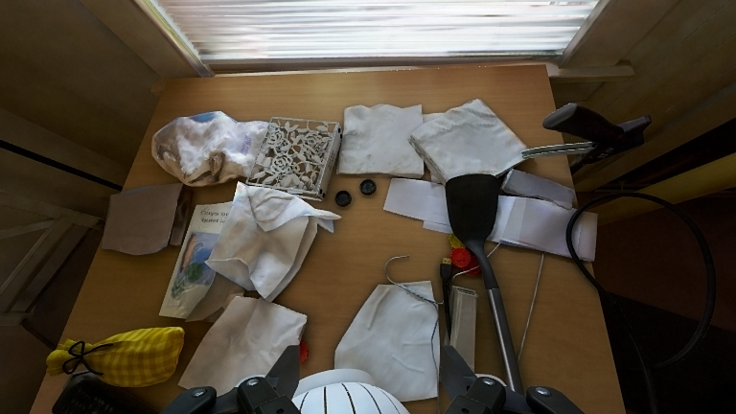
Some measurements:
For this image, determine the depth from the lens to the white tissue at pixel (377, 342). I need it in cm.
About 38.3 cm.
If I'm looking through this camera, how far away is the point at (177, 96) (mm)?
Estimated at 608 mm.
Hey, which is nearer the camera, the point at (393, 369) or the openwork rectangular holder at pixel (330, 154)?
Should be the point at (393, 369).
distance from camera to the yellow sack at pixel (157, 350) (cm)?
Roughly 36.2 cm.
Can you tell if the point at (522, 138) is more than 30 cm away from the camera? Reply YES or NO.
YES.
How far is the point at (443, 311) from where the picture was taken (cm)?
It's 39.2 cm away.
